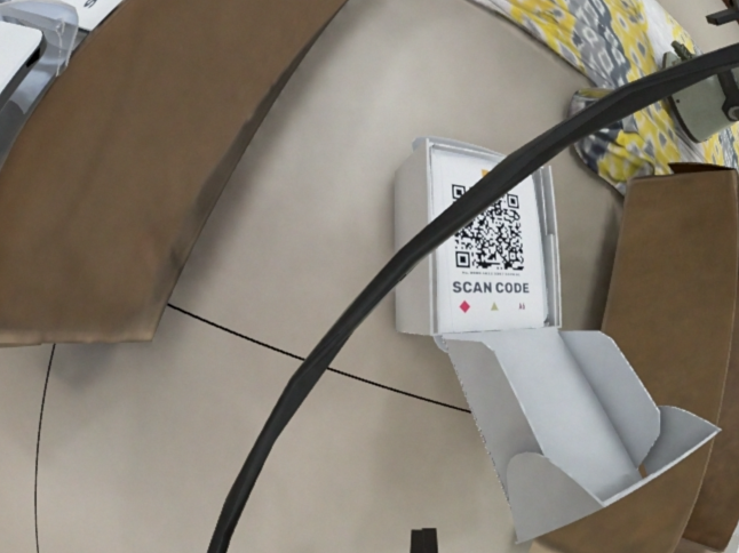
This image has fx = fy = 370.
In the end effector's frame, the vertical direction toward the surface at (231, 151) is up.
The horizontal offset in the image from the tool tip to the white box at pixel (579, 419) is 10.9 cm right.
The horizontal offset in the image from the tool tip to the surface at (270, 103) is 11.3 cm left.
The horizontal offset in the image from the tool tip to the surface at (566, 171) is 18.3 cm right.
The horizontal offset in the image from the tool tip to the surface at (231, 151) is 13.1 cm left.
